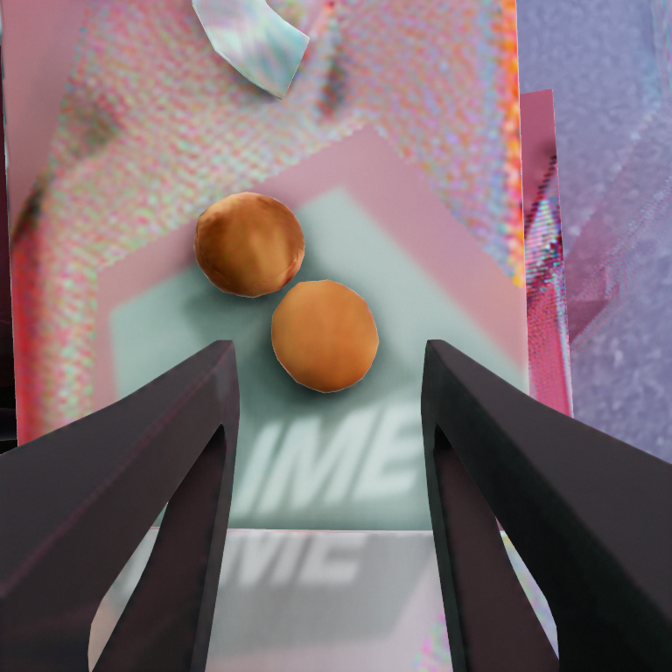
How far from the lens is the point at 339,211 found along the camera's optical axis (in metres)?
0.135

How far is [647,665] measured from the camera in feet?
0.121

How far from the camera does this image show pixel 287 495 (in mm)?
128

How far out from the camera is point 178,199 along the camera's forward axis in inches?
5.36

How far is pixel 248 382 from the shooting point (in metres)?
0.131

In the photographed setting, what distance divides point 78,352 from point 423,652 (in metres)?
0.088

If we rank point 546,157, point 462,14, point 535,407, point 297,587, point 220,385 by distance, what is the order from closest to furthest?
point 535,407
point 220,385
point 297,587
point 462,14
point 546,157

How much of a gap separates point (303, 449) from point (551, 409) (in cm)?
6.9

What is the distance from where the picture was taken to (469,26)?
14.0cm

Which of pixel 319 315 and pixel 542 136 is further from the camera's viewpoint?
pixel 542 136

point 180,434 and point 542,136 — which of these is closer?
point 180,434

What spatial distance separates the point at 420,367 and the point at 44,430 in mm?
77

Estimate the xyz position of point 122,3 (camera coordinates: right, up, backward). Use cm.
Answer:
(-4.7, 7.3, -14.2)

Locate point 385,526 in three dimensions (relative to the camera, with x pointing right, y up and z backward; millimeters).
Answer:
(10, -37, -127)

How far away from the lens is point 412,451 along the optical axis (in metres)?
0.129

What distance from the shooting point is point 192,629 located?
0.082 meters

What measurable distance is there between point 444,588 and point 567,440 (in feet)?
0.137

